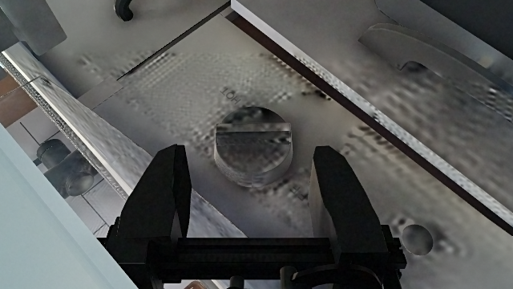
**Question:** How much space is there between your fingertips and the gray stove knob?
A) 0.031m B) 0.065m C) 0.296m D) 0.139m
**Answer:** A

**Question:** How far is point <354, 166> beyond where the jaws currently end, along the gripper axis?
A) 0.066m B) 0.031m
**Answer:** B

**Question:** Quick check: fingertips to point <419, 172>, along the approach axis, how far?
A) 0.028m B) 0.013m
**Answer:** A

**Question:** How far apart are the jaw tips and point <244, 20>?
A) 0.090m B) 0.146m
**Answer:** B

**Question:** Hey, is the hand aimed at point <354, 166> to within about 0.05m?
A) Yes B) No
**Answer:** B

